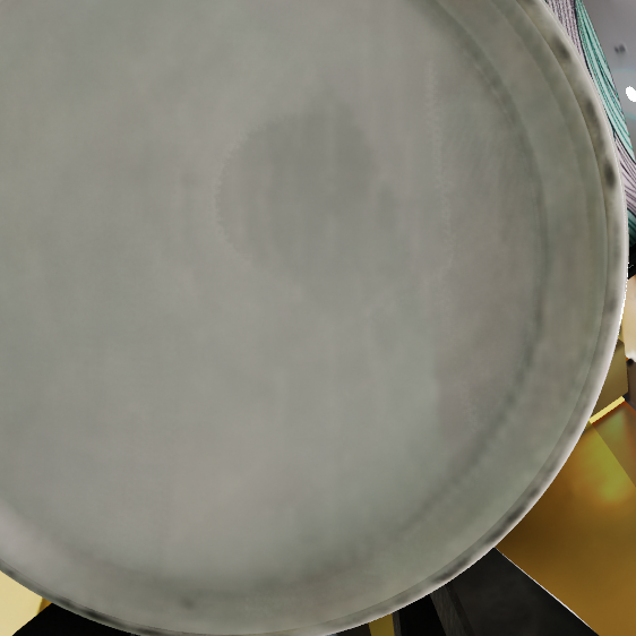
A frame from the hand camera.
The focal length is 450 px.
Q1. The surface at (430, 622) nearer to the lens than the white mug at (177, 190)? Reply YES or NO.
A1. NO.

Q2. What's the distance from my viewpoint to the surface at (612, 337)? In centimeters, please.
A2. About 3.1cm.

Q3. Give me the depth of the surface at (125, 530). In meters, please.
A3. Roughly 0.037m from the viewpoint.

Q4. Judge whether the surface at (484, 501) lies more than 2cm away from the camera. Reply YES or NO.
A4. YES.

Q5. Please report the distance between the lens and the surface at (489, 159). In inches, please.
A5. Its depth is about 1.3in.

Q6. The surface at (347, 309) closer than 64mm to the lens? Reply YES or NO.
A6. YES.

